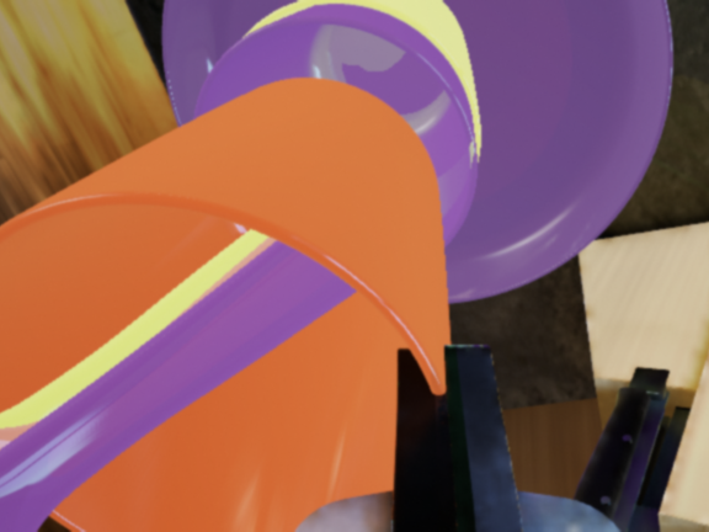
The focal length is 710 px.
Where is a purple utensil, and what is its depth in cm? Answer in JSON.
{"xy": [168, 382], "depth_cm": 11.5}
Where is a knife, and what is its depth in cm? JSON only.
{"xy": [633, 423], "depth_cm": 25.7}
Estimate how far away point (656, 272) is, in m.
0.33
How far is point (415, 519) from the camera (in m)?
0.08
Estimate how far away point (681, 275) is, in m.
0.33
